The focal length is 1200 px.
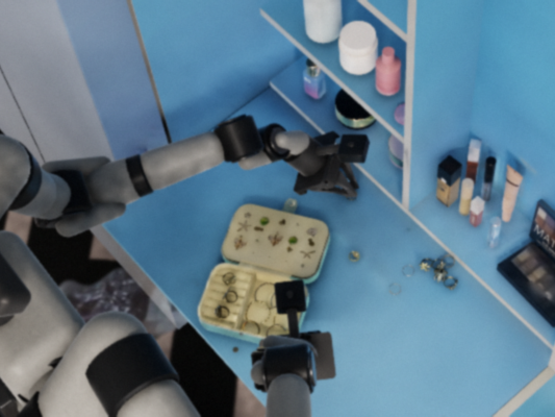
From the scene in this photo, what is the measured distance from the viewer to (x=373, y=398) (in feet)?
5.947

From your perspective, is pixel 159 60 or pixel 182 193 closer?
pixel 159 60

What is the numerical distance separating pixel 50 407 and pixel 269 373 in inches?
11.06

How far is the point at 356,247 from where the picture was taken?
1.941 m

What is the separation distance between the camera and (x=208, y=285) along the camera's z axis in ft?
6.214

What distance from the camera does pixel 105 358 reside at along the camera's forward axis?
4.264 feet

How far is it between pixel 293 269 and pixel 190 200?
230 mm

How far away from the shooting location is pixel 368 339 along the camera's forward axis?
1.861 meters

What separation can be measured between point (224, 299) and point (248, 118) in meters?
0.298

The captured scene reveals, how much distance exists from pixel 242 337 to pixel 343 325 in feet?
0.523

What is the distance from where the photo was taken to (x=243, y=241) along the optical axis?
6.346 ft

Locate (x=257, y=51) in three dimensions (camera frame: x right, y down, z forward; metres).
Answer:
(-0.033, -0.263, 2.009)

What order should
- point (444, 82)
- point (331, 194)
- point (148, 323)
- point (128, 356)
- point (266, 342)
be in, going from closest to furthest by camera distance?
point (128, 356)
point (266, 342)
point (444, 82)
point (331, 194)
point (148, 323)

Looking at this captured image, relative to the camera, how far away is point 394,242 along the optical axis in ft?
6.366

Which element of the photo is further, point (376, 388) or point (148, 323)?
point (148, 323)

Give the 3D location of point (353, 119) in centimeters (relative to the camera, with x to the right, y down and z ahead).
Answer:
(12.7, -14.9, 200.1)

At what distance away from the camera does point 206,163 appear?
5.906 ft
